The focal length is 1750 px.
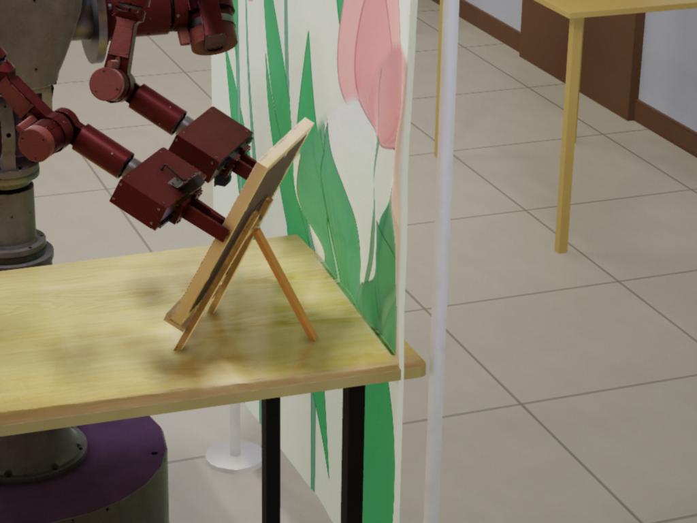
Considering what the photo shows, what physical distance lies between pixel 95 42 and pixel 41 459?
31.43 inches

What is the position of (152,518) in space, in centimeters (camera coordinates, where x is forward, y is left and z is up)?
(331.0, 37.0, -48.6)

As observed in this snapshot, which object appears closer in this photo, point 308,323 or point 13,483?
point 308,323

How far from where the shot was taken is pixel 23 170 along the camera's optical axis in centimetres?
309.9

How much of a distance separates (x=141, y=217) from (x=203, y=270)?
0.474ft

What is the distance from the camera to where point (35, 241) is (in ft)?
10.451

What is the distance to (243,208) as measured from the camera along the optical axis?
2.642 meters

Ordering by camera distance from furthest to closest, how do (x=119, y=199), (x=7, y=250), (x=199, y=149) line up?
(x=7, y=250)
(x=199, y=149)
(x=119, y=199)

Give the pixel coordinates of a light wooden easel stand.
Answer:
(187,325)

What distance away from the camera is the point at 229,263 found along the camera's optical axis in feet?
9.020

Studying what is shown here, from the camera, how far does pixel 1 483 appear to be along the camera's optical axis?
324.9 centimetres

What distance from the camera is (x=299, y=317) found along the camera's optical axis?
9.276ft

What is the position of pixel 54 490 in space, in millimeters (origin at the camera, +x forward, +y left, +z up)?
(3231, 542, -423)

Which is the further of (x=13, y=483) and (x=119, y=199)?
(x=13, y=483)

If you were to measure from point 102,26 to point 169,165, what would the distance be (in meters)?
0.416

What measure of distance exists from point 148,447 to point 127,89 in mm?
853

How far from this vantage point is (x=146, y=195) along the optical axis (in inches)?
102.37

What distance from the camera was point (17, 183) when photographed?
3.099 meters
